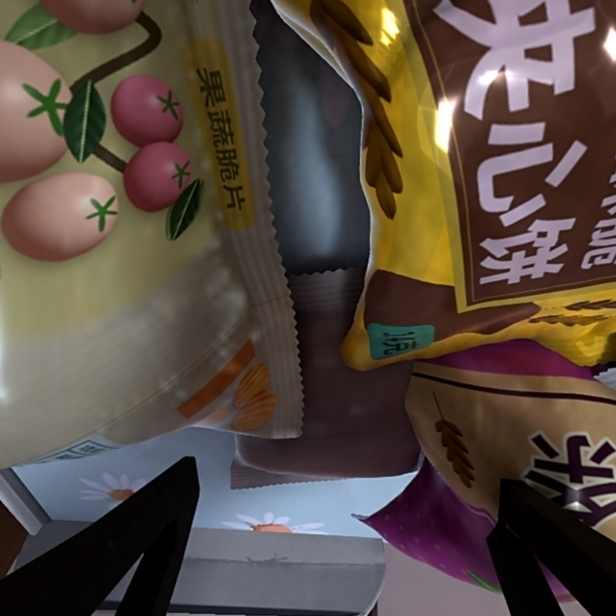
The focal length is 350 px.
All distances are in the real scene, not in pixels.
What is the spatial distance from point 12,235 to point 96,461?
0.180 meters

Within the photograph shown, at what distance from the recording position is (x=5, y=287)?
0.040 m

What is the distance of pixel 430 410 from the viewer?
9.3 cm

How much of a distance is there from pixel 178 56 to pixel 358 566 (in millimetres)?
259

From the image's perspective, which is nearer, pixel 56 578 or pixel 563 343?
pixel 56 578

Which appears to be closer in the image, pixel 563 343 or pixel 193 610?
pixel 563 343

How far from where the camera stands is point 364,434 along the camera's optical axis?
10.7 cm

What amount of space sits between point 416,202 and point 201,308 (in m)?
0.038

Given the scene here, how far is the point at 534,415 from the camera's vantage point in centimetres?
8.4

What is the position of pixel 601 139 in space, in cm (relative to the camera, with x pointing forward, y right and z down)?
(3.8, 3.4, -2.0)

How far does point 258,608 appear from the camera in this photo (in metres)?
0.201

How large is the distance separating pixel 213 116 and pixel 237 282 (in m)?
0.028

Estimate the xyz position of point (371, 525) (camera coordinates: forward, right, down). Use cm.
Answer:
(13.3, 2.4, 7.9)

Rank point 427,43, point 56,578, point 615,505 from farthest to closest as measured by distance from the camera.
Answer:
point 615,505
point 56,578
point 427,43

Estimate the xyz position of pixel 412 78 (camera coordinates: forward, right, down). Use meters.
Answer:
(0.037, 0.012, -0.026)

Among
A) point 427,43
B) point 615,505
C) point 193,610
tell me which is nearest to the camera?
point 427,43

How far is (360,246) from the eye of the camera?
10.0 centimetres

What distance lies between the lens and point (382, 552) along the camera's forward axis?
8.83 inches

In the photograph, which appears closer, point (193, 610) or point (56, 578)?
point (56, 578)

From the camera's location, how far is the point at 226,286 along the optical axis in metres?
0.063

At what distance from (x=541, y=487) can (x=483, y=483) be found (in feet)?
0.041

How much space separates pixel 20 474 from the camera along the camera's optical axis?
0.192 meters

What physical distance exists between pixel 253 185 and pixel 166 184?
0.048 feet
